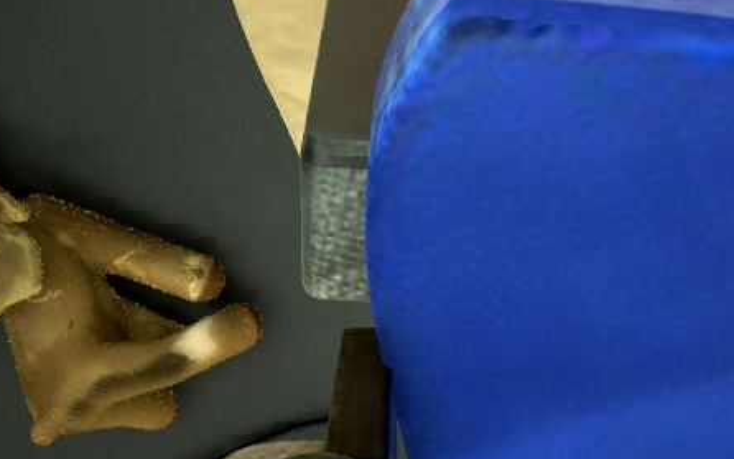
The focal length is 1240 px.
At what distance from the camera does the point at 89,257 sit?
64.8 centimetres

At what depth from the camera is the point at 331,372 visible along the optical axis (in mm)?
727

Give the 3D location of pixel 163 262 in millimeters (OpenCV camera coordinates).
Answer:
(-107, 17, 657)

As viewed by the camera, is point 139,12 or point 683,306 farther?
point 139,12

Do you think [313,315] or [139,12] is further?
[313,315]

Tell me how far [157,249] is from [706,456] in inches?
20.77

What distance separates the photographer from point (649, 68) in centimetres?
12.3

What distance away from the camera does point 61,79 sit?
2.044 ft

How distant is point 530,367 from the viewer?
0.478 feet

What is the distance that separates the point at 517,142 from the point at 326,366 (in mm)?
604

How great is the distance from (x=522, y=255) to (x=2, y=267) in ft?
1.658

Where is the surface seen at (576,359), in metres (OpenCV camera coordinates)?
(0.025, 0.015, 0.145)

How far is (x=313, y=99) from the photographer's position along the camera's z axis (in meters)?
0.194

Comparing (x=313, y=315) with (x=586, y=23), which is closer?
(x=586, y=23)

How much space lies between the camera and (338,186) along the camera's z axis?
18.8 cm

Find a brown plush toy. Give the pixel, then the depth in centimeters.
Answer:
(69, 361), 62.6 centimeters

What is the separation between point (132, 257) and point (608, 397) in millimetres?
527

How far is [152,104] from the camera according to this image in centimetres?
62.9
